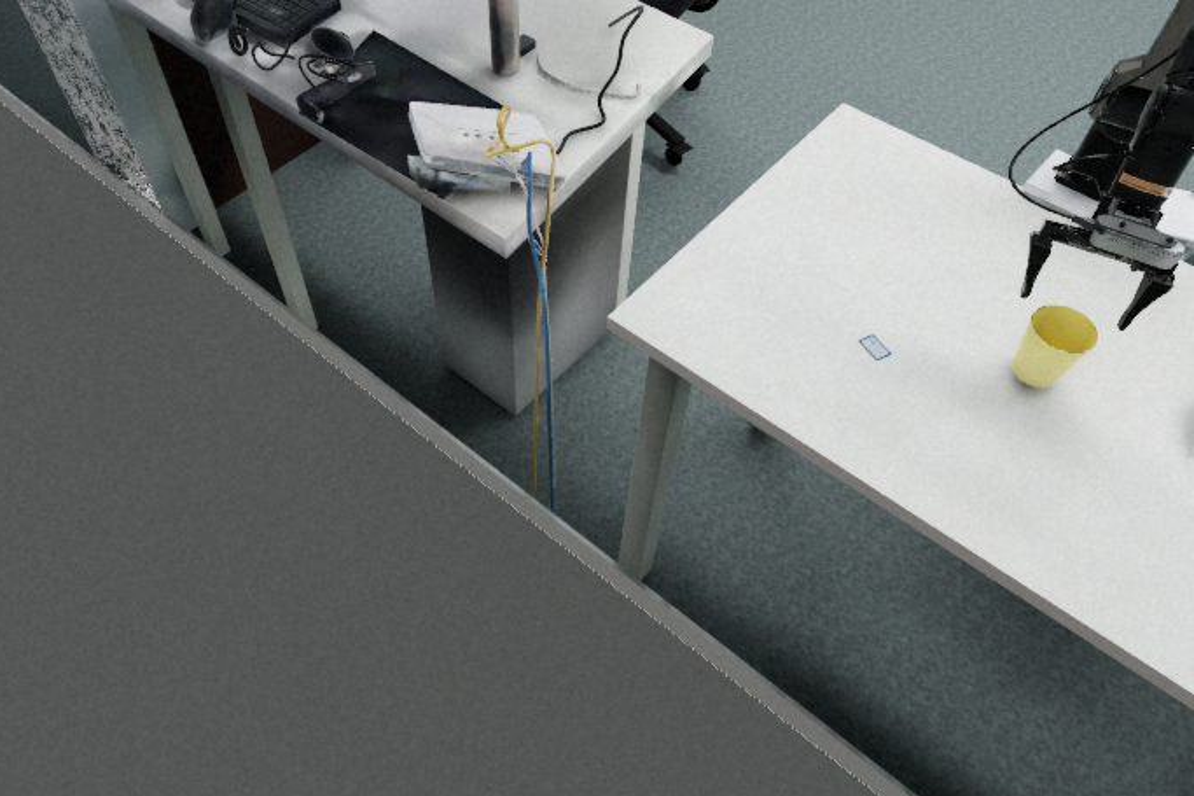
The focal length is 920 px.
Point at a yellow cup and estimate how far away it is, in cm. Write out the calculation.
Position in the image: (1056, 340)
Opposite edges: (1028, 323), (1072, 367)
Apparent span = √((1072 − 1028)² + (367 − 323)²) = 62 px
Actual span ≈ 7.3 cm
Depth = focal length × actual span / apparent span = 920 × 7.3 / 62 = 108.3 cm
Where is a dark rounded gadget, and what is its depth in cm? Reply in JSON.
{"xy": [208, 13], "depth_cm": 155.9}
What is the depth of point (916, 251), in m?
1.29
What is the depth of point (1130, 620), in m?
0.98
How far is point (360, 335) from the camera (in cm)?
220.1
